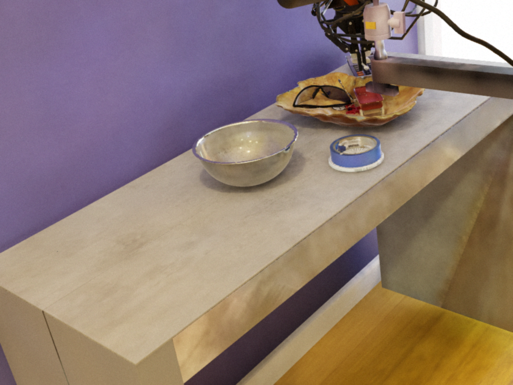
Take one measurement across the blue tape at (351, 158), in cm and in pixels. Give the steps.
Real size ≈ 9.2 cm
Opposite edges: (330, 153), (380, 148)
Size in pixels = sqrt((380 - 330)^2 + (153 - 148)^2) = 50 px
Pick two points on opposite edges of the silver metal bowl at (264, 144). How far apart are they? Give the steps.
Real size ≈ 17.2 cm
Opposite edges: (200, 161), (294, 144)
Size in pixels = sqrt((294 - 200)^2 + (161 - 144)^2) = 96 px
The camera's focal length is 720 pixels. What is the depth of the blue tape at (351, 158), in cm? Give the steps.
Depth = focal length * real size / size in pixels = 720 * 9.2 / 50 = 132.5 cm
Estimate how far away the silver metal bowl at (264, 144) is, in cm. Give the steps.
Depth = focal length * real size / size in pixels = 720 * 17.2 / 96 = 129.0 cm
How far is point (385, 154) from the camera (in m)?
1.377
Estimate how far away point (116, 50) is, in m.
1.368
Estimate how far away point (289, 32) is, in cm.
174.7
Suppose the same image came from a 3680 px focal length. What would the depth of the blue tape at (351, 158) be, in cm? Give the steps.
Depth = focal length * real size / size in pixels = 3680 * 9.2 / 50 = 677.1 cm
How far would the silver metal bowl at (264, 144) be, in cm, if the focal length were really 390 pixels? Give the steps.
Depth = focal length * real size / size in pixels = 390 * 17.2 / 96 = 69.9 cm
